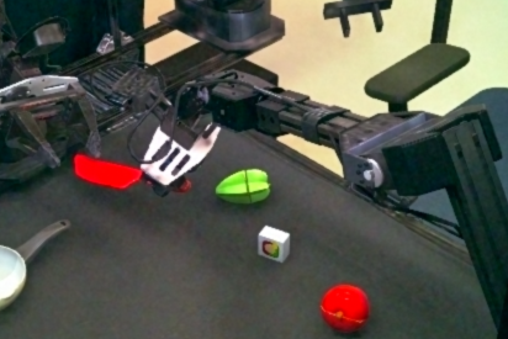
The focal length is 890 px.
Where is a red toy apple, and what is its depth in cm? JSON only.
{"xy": [348, 294], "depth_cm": 107.3}
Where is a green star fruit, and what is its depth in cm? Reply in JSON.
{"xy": [236, 190], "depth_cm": 129.2}
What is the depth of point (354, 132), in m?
0.81
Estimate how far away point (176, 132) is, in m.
1.10
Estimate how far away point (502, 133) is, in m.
1.68
